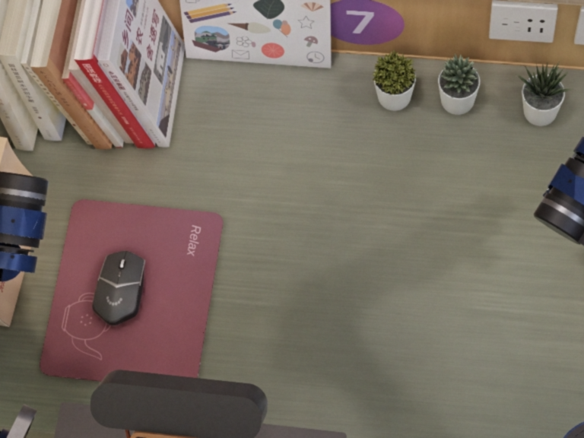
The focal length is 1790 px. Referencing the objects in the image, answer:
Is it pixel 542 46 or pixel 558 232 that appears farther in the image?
pixel 542 46

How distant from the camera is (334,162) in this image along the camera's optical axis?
8.120ft

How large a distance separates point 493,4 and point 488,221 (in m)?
0.294

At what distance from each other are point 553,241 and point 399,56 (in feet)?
1.081

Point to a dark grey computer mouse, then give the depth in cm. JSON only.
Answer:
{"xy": [118, 280], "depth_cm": 237.5}

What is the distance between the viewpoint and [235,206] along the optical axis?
2.453 meters

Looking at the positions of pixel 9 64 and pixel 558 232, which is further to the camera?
pixel 9 64

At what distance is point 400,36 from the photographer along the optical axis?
8.197ft

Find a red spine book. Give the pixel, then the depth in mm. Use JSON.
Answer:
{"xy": [93, 31], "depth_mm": 2304}

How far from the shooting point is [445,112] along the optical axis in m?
2.500

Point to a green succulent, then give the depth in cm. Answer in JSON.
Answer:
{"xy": [452, 84], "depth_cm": 243.5}

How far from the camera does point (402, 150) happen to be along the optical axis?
2478 millimetres

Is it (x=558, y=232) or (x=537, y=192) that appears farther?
(x=537, y=192)

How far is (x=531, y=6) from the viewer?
238.1 cm

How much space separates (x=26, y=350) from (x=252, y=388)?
82.1 cm

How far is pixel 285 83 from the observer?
2533 millimetres

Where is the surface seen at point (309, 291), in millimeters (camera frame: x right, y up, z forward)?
(23, -97, 2393)

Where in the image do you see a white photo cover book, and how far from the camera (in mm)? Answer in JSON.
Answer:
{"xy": [134, 55], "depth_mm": 2374}

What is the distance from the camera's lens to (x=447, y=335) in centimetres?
235.6

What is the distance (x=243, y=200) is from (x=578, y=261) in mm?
463

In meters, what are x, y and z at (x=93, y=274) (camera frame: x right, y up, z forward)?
(-0.268, -0.075, 2.414)
